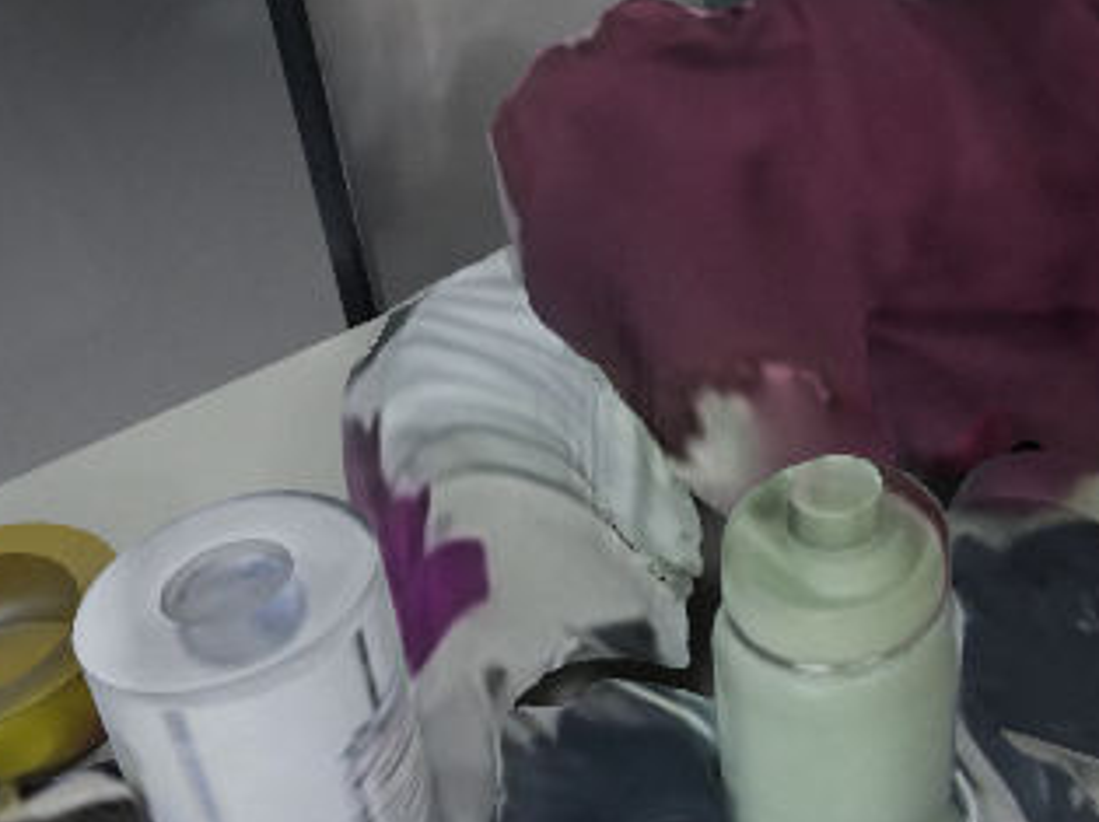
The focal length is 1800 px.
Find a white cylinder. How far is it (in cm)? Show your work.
Position in the image: (320, 806)
Opposite edges: (133, 798), (409, 692)
Size in pixels = sqrt((409 - 133)^2 + (798 - 692)^2) = 296 px
Actual size ≈ 9.3 cm
Distance = focal length * actual size / size in pixels = 1800 * 9.3 / 296 = 56.6 cm
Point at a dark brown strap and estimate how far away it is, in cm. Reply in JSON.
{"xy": [96, 806], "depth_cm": 70.1}
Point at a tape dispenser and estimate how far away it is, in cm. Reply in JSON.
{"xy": [1058, 638], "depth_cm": 65.7}
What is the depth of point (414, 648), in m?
0.678
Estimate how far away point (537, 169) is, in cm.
84.2
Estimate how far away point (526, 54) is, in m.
1.168
